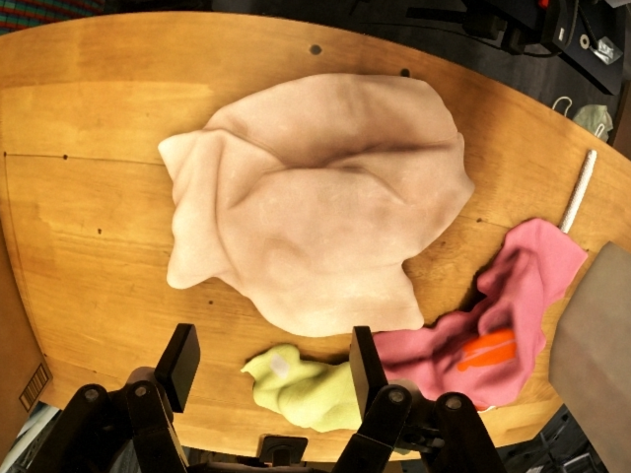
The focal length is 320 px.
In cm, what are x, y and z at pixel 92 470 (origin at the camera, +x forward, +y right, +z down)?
(6.7, -7.2, 7.6)

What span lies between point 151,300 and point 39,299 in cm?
18.2

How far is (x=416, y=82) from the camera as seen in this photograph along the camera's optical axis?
227 millimetres

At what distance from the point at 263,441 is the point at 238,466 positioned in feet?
1.391

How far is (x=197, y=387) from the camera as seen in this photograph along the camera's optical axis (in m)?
0.373

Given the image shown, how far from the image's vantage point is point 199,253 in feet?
0.881

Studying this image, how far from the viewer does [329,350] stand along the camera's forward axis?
0.358 metres

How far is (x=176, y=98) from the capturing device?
24.6 cm

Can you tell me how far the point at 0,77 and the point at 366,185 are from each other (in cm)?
41.2

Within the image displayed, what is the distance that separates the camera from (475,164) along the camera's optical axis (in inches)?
11.28

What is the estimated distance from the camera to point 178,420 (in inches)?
15.75

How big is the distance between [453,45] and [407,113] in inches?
43.69

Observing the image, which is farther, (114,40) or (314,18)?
(314,18)

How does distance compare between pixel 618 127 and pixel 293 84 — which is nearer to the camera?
pixel 293 84

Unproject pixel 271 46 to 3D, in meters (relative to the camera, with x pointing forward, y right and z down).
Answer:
(0.237, -0.035, -0.160)

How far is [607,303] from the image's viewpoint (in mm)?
298

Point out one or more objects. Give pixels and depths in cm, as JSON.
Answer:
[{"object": "light pink cloth", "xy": [326, 256], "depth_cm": 23.7}, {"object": "small plastic bag", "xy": [603, 48], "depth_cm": 27.8}, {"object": "yellow-green cloth", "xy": [293, 381], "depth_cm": 33.4}, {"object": "white rope", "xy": [568, 216], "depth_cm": 30.4}]

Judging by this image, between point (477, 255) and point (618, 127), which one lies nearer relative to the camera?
point (477, 255)
